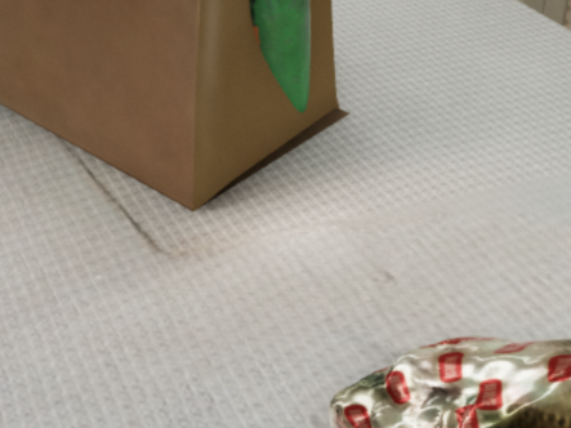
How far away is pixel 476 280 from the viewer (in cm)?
54.4

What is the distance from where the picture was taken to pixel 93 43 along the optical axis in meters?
0.624

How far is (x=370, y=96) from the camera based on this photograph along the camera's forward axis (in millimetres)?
732

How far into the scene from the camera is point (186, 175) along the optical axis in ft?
1.991

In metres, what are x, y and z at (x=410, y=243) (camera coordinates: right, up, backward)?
(0.083, -0.019, -0.577)

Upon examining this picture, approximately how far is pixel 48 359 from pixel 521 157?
36.6 centimetres

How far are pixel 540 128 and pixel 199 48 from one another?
0.938 ft

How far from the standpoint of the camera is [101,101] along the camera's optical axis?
0.644 m

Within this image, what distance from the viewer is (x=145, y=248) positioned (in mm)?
586

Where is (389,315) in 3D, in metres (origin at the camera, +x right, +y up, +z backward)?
(0.063, -0.061, -0.523)

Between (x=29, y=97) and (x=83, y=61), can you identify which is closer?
(x=83, y=61)

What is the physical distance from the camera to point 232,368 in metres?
0.495

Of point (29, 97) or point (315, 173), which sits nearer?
point (315, 173)

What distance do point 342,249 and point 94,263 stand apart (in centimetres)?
16.0

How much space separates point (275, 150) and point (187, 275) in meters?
0.151

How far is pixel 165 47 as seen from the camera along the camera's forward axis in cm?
57.5

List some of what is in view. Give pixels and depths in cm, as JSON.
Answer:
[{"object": "brown paper bag", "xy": [72, 10], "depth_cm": 62.6}]

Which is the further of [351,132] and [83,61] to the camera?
[351,132]
